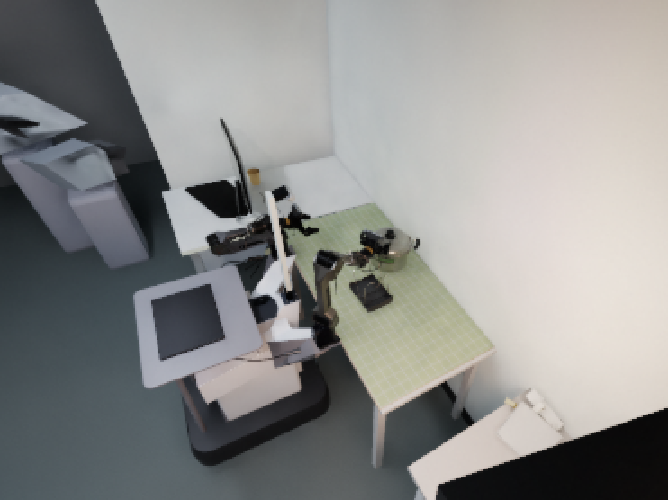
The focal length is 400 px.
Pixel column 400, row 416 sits 2.25 meters from the camera.
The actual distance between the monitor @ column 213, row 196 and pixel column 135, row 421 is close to 1.29 meters.
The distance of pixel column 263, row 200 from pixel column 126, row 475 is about 1.54 meters.
